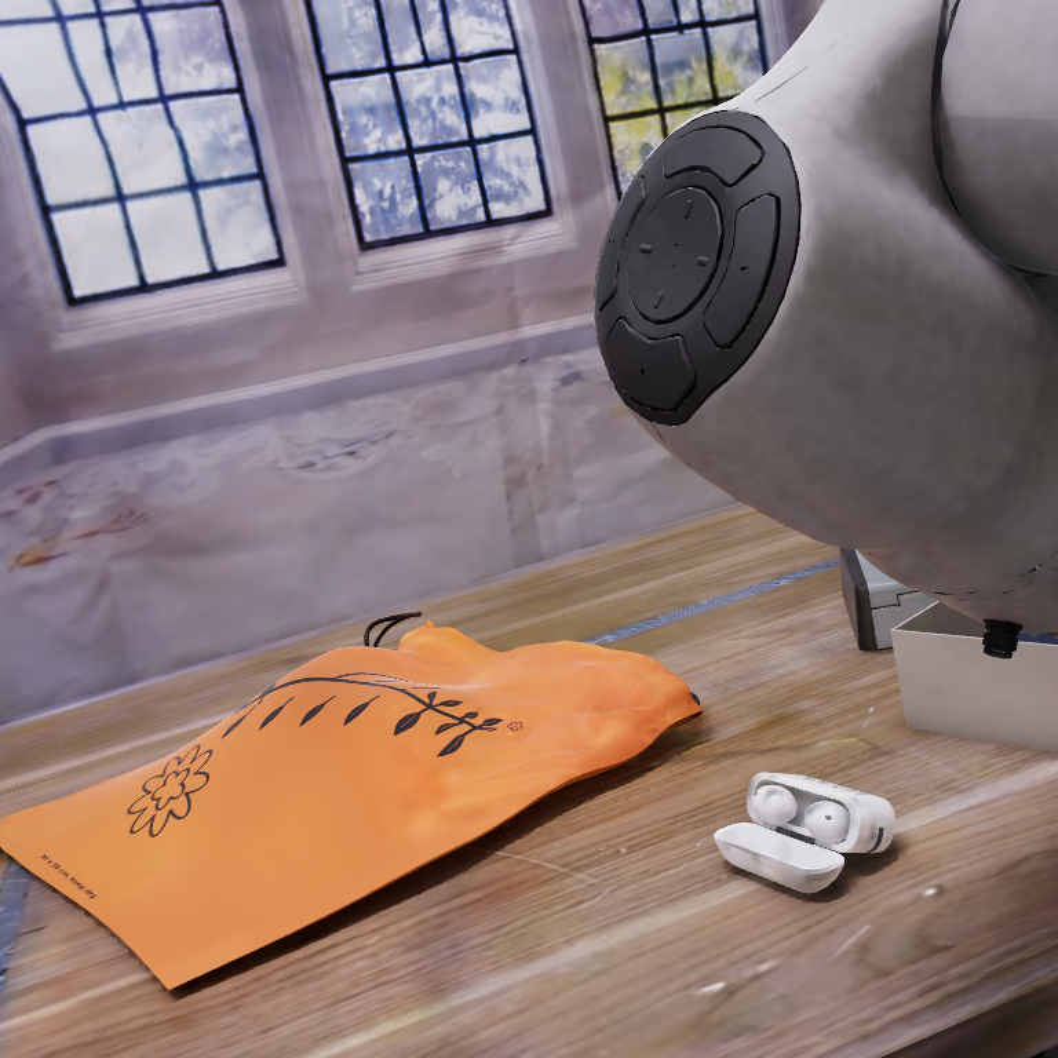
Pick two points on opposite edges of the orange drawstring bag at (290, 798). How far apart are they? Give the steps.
Physical span: about 29.9 cm
Edge pixels: (82, 907), (592, 643)
Apparent span = sqrt((592 - 82)^2 + (907 - 643)^2) = 574 px
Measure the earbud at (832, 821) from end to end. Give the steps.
Physical span: about 1.8 cm
Edge pixels: (804, 821), (849, 821)
Apparent span = 849 - 804 = 45 px
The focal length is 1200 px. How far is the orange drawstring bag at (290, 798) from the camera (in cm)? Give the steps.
Distance from the camera = focal length * physical span / apparent span = 1200 * 29.9 / 574 = 62.5 cm
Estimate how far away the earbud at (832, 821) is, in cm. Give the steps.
Distance from the camera = focal length * physical span / apparent span = 1200 * 1.8 / 45 = 48.0 cm
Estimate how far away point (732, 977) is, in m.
0.43
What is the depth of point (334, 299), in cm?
99.9
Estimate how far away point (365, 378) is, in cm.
101.4
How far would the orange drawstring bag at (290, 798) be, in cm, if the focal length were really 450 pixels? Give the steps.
Distance from the camera = focal length * physical span / apparent span = 450 * 29.9 / 574 = 23.4 cm
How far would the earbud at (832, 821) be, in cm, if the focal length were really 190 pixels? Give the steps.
Distance from the camera = focal length * physical span / apparent span = 190 * 1.8 / 45 = 7.6 cm
